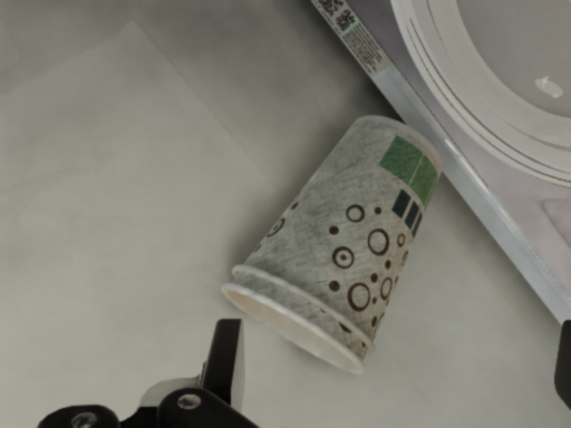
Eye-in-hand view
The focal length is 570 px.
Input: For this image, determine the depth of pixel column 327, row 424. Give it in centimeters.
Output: 35.7 centimeters.
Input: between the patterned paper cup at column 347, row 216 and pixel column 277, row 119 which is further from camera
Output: Pixel column 277, row 119.
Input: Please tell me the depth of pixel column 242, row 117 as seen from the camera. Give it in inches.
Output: 13.7 inches.
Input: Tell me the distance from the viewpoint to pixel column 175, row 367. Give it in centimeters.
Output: 33.1 centimeters.
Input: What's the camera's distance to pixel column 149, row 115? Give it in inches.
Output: 13.0 inches.
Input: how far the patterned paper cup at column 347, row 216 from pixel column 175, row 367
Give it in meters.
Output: 0.135 meters.
